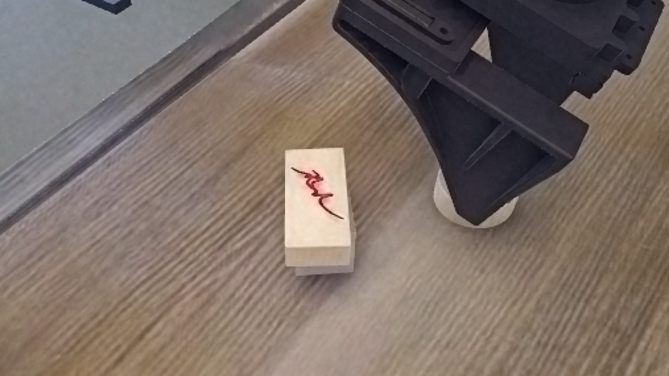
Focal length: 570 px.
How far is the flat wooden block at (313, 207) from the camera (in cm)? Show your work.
Real size ≈ 2.8 cm
Opposite edges: (285, 207), (348, 207)
Size in the image = 348 − 285 = 63 px
Distance from the camera = focal length × real size ÷ size in the image = 570 × 2.8 ÷ 63 = 25.3 cm
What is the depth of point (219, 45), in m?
0.401
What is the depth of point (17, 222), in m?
0.325
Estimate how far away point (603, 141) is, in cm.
33.0
